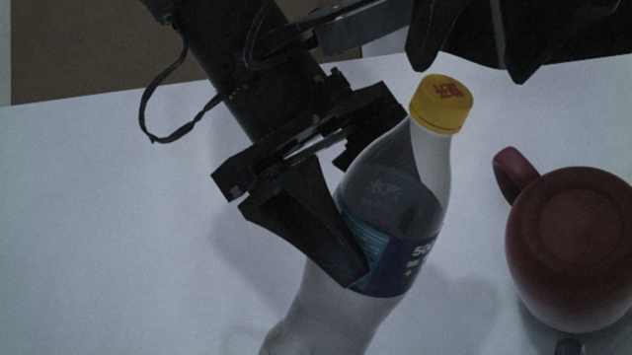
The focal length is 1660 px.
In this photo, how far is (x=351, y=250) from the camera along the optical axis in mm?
899

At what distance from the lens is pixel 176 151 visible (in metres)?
1.17

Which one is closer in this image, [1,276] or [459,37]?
[1,276]

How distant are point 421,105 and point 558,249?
0.603ft

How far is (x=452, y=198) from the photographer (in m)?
1.12

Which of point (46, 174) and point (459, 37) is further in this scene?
point (459, 37)

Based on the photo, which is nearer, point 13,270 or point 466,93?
point 466,93

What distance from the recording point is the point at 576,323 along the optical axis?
1.04m

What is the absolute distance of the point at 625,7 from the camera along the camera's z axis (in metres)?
1.51

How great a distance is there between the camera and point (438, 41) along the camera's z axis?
82.6 cm

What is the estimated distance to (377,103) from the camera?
3.230 feet

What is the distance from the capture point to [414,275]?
0.93 metres

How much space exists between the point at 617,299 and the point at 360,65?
0.898ft

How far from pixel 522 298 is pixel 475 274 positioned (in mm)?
54

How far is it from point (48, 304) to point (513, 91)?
352mm

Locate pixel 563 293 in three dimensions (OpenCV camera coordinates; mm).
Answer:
(149, 70, 1001)

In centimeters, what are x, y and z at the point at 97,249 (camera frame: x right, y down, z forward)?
(-15.1, 5.0, 114.4)
